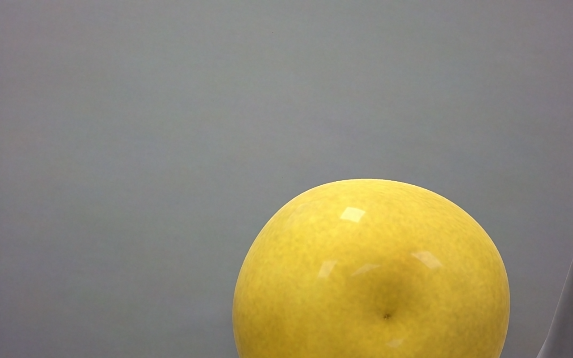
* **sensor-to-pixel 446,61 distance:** 729 mm
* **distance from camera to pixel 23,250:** 537 mm
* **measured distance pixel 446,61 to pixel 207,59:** 108 mm
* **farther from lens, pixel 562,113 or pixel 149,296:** pixel 562,113
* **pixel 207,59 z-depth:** 712 mm
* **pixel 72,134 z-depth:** 627 mm
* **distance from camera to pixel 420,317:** 413 mm
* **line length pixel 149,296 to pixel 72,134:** 132 mm
